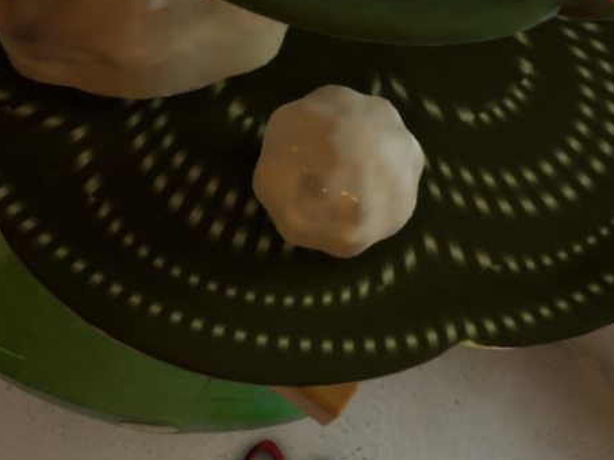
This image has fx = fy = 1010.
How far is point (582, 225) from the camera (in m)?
0.330
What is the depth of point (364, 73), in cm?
33.1
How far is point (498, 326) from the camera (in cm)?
30.6
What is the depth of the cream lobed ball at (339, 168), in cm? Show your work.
Actual size: about 4.7 cm
Edges: (317, 249), (361, 93)
Size in pixels = sqrt((361 - 317)^2 + (249 - 93)^2) = 162 px
Distance = focal length * actual size / size in pixels = 1010 * 4.7 / 162 = 29.3 cm
